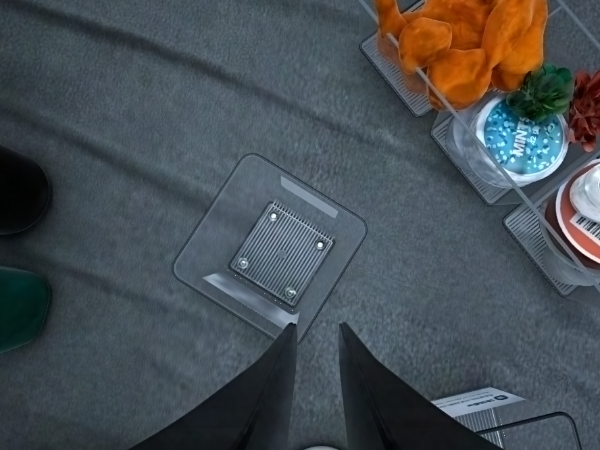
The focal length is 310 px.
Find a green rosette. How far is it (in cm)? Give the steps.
Pixel: (555, 98)
Opposite edges: (525, 76), (564, 112)
Apparent span = √((564 − 525)² + (112 − 76)²) = 53 px
True span ≈ 4.3 cm
Depth = focal length × true span / apparent span = 310 × 4.3 / 53 = 25.2 cm
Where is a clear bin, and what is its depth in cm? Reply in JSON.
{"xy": [289, 255], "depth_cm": 28.4}
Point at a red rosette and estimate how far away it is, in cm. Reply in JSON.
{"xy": [584, 108], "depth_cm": 24.7}
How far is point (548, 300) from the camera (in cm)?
29.1
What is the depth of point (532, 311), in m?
0.290
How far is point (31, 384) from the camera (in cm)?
27.6
